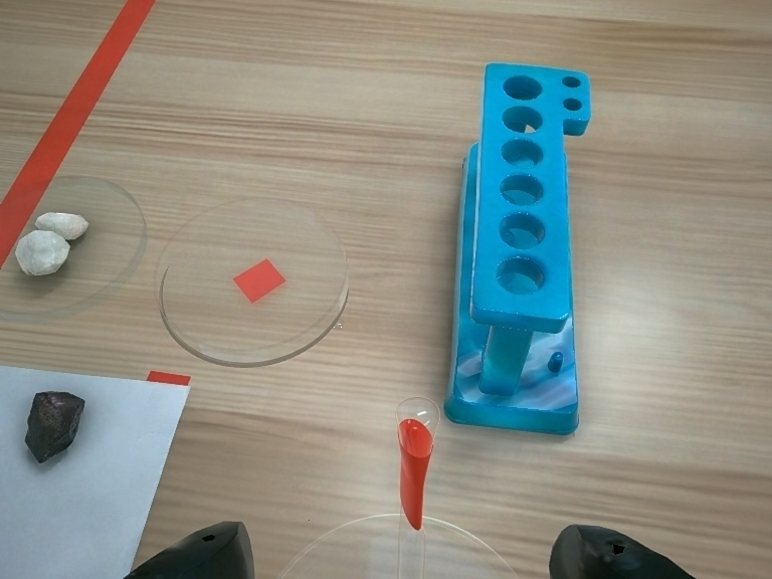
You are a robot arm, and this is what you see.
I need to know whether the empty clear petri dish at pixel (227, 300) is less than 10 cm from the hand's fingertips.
Nope.
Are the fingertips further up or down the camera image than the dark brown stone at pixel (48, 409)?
In the camera image, the fingertips appear further down.
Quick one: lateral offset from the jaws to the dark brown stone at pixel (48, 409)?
14.4 cm to the left or so.
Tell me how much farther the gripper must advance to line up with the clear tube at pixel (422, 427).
Approximately 2.9 cm.
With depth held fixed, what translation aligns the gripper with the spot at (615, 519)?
Adjust 9.1 cm to the right and 10.8 cm down.
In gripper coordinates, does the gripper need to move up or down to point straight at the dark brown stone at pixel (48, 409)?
For pointing at the dark brown stone at pixel (48, 409), the required vertical shift in the tool frame is down.
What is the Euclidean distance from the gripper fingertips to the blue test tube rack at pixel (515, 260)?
Approximately 15.5 cm.
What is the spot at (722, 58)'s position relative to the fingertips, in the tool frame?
Travel 22.3 cm to the right, 5.5 cm up and 38.0 cm forward.
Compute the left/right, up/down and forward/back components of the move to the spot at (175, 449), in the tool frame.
Using the gripper's own axes, the move from the fingertips to the spot at (175, 449) is 9.4 cm to the left, 9.1 cm down and 14.6 cm forward.
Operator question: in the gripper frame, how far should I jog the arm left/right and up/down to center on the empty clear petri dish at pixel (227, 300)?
Aligning the claw with the empty clear petri dish at pixel (227, 300) in the tool frame takes 8.2 cm to the left and 4.8 cm down.
